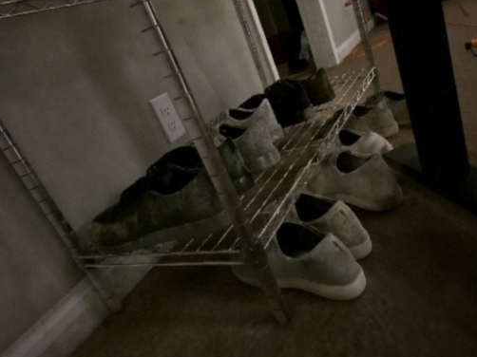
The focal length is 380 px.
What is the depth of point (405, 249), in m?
0.613
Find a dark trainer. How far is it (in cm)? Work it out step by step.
Pixel: (186, 212)
Endpoints: (147, 173), (163, 243)
Apparent size = √((163 − 147)² + (243 − 173)²) = 72 px
Actual size ≈ 11.6 cm
Depth = focal length × actual size ÷ apparent size = 380 × 11.6 ÷ 72 = 61.2 cm
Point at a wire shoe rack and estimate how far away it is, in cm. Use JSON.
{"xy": [265, 275], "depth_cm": 52.3}
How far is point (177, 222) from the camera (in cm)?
57.9
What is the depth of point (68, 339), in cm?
67.7
